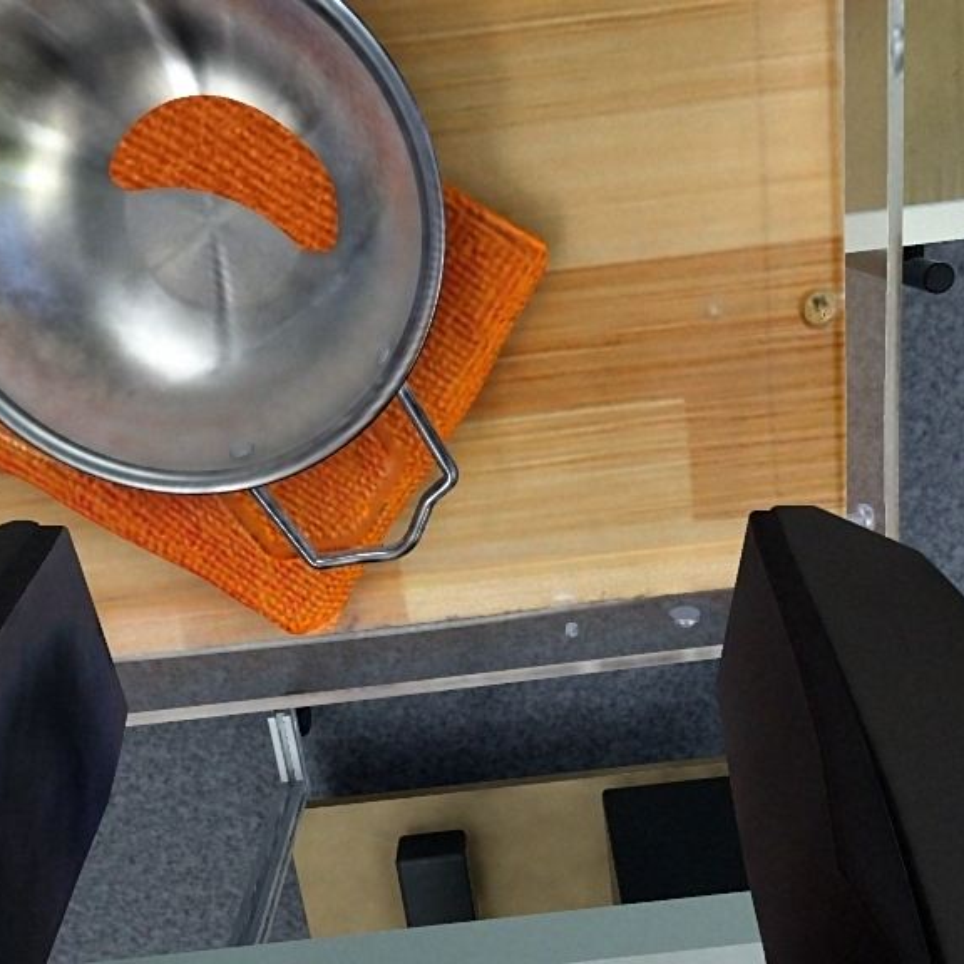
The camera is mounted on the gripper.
How far in front of the end effector tip, along its axis, is the silver wok style pan @ column 82, row 293?
[A] 5.9 cm [B] 12.0 cm
Answer:
B
Along the tool's pointing axis, how far past the tip is point column 233, row 417?
[A] 10.6 cm [B] 15.6 cm
Answer:
A
How far off is point column 7, row 205 from the hand's fingertips?
[A] 68.3 cm [B] 14.9 cm [C] 7.0 cm [D] 31.9 cm
Answer:
B
